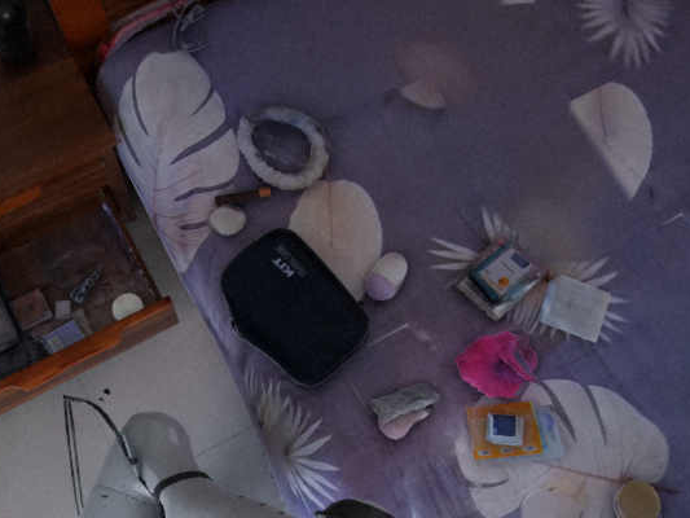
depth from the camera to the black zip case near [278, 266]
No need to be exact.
7 feet
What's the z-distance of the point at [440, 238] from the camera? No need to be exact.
7 feet
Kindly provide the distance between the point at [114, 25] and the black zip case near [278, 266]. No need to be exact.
2 feet
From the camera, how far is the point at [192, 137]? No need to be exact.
7 feet
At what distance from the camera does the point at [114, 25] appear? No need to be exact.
8 feet
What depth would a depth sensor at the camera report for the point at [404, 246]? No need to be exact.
7 feet
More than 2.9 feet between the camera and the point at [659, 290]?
yes
